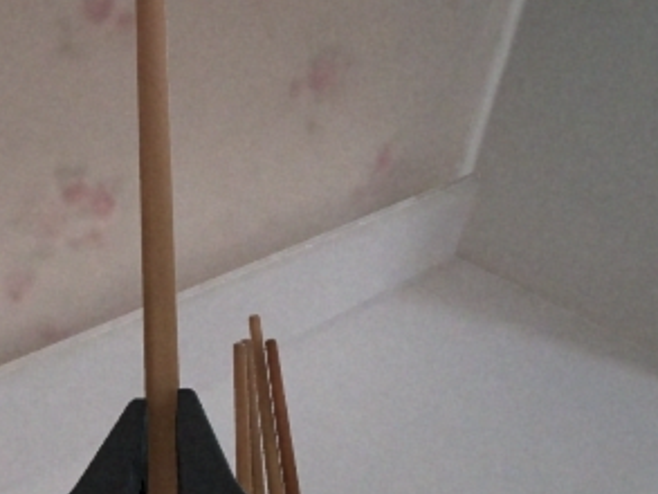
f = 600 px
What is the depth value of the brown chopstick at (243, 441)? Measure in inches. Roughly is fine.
8
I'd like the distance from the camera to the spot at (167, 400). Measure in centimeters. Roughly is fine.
11
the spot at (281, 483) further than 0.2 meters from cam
Yes
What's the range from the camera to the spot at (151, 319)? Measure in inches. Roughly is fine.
4
